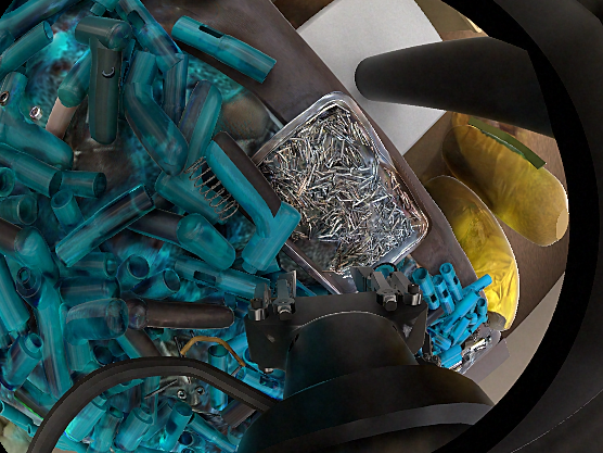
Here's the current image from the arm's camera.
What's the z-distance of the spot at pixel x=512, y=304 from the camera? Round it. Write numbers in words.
sixty-five centimetres
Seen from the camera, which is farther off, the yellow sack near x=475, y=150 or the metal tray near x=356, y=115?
the yellow sack
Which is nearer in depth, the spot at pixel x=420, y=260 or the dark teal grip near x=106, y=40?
the dark teal grip near x=106, y=40
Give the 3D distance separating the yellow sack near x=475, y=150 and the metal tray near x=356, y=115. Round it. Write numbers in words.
eighty-seven centimetres
